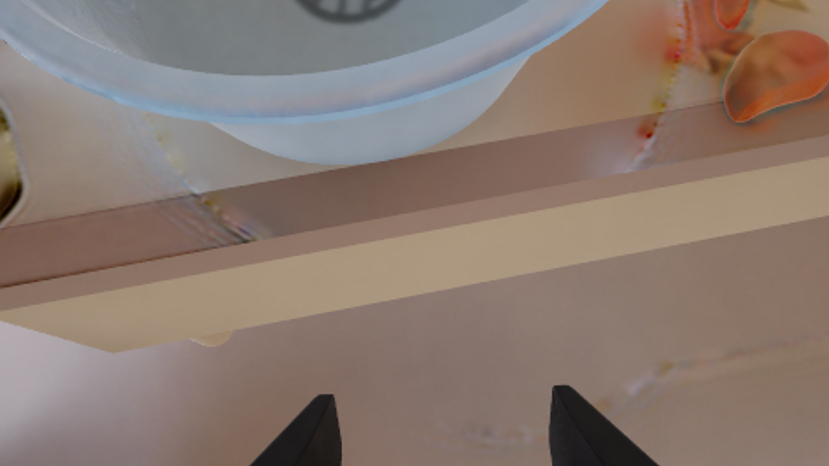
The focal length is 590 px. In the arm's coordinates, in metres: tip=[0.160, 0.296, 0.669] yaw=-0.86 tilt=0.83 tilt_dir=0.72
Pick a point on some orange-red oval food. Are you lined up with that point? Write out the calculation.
Orange-red oval food: pixel (777, 81)
Where the gripper would land if lowered straight down: (450, 445)
Error right in the picture ≈ 0.170 m
Error up in the picture ≈ 0.162 m
Picture right, in the arm's axes = (cos(yaw), sin(yaw)) = (cos(-0.86), sin(-0.86)) = (0.652, -0.758)
Picture up, in the arm's axes = (-sin(yaw), cos(yaw)) = (0.758, 0.652)
Move = error right * picture right + error up * picture up = 0.170 * (0.652, -0.758) + 0.162 * (0.758, 0.652) = (0.234, -0.023) m
Goal = tip + move = (0.160, 0.296) + (0.234, -0.023) = (0.394, 0.273) m
Length of the move = sqrt(0.234^2 + (-0.023)^2) = 0.235 m
Lined up (within 0.02 m)? 0.235 >= 0.02, so no
